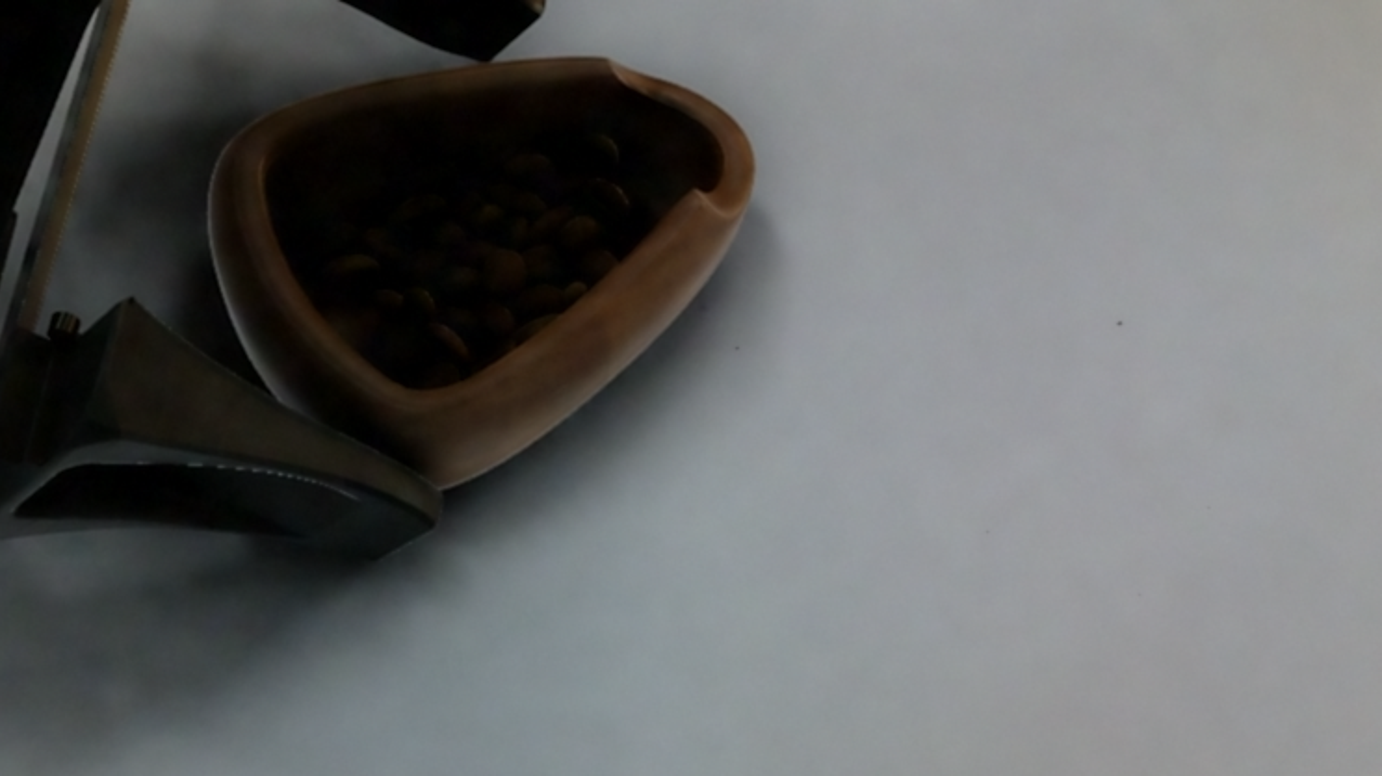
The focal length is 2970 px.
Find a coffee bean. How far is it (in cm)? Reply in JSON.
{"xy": [456, 279], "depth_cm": 52.1}
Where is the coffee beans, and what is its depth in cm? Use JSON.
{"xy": [404, 344], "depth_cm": 51.6}
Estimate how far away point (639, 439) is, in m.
0.518
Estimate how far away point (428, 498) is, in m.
0.488
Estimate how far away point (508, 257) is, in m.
0.521
